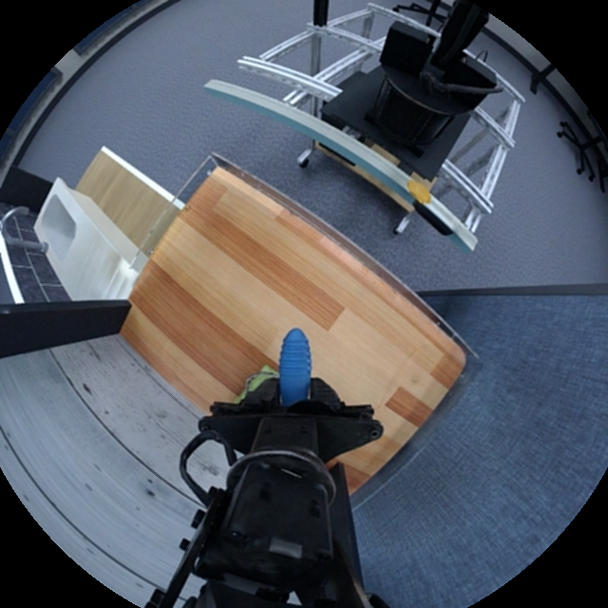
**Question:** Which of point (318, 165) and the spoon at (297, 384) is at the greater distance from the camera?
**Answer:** point (318, 165)

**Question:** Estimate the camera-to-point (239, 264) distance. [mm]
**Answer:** 246 millimeters

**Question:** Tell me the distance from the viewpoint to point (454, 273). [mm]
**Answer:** 842 millimeters

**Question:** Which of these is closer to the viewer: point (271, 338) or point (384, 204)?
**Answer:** point (271, 338)

